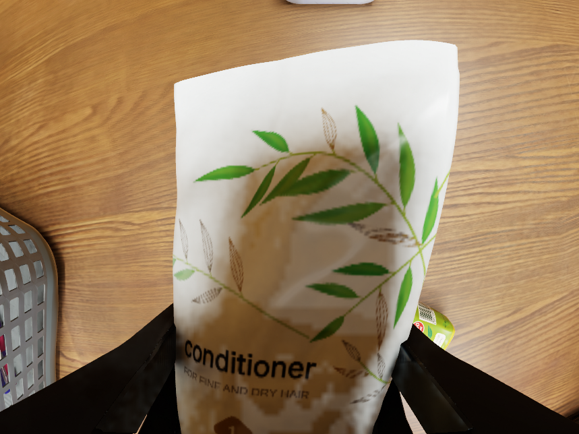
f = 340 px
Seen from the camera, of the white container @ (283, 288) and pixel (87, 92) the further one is pixel (87, 92).
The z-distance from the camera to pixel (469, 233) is 29.9 cm.
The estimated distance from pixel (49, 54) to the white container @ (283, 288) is 43.2 cm.
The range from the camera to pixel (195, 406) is 6.6 cm.
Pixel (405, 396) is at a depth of 5.9 cm.
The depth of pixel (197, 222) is 7.4 cm.
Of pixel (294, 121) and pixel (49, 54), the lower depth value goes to pixel (294, 121).
